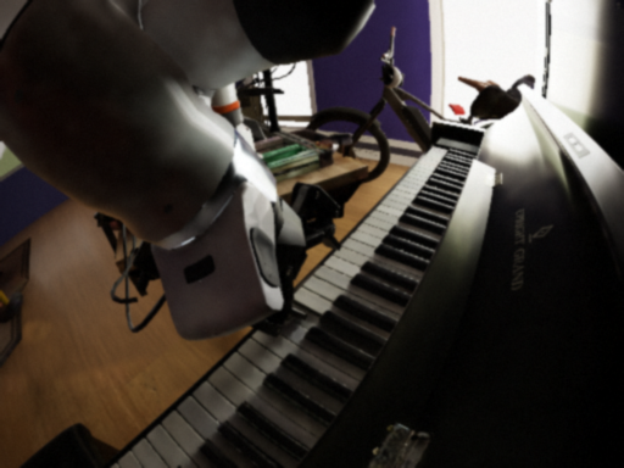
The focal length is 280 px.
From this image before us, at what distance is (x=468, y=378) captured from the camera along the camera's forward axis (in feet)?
0.389

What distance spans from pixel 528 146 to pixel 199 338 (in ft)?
1.527

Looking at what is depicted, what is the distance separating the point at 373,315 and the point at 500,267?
0.153m

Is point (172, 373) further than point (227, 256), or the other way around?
point (172, 373)

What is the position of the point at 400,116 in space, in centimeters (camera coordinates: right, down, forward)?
(56.3, -74.9, 161.5)

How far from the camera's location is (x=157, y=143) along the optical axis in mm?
99

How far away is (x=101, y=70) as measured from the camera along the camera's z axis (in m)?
0.068

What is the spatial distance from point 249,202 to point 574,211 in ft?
0.691

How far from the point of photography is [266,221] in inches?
6.11

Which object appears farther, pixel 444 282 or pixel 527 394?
pixel 444 282

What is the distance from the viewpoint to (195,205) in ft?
0.412

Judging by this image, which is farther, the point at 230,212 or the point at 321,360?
the point at 321,360

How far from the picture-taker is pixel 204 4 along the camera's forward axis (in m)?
0.091

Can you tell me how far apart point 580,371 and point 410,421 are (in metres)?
0.088

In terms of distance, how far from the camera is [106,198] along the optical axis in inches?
3.88

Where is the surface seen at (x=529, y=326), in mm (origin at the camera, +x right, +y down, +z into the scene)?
(118, 50, 114)

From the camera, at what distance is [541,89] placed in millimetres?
449

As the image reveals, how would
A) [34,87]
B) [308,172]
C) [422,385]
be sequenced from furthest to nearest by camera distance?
1. [308,172]
2. [422,385]
3. [34,87]

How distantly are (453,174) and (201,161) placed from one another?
0.599 meters

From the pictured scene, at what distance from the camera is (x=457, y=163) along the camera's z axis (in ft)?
2.100

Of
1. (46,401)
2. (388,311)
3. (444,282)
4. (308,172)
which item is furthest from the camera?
(46,401)

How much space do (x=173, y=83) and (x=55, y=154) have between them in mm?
58

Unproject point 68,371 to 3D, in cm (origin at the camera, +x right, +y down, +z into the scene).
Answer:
(-128.5, 72.4, 95.2)
